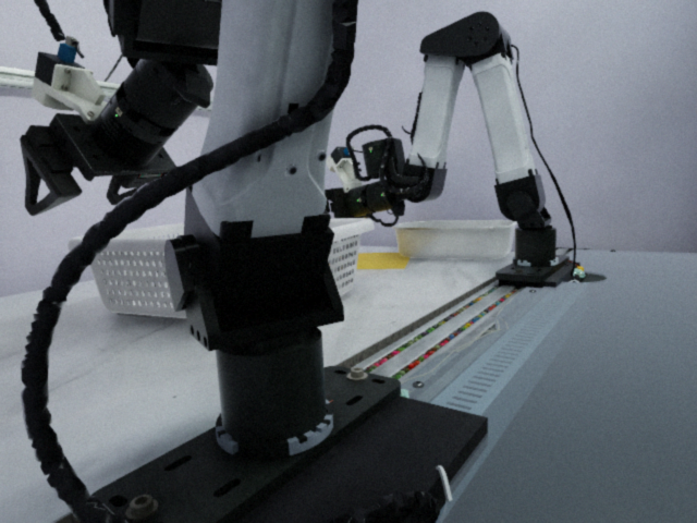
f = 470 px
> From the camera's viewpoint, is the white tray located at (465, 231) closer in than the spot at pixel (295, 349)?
No
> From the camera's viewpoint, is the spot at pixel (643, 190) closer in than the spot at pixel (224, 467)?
No
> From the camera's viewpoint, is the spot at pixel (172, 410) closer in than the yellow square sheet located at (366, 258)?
Yes
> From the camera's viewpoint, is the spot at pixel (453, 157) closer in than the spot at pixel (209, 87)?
No
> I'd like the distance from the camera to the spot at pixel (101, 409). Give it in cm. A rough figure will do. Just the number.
36
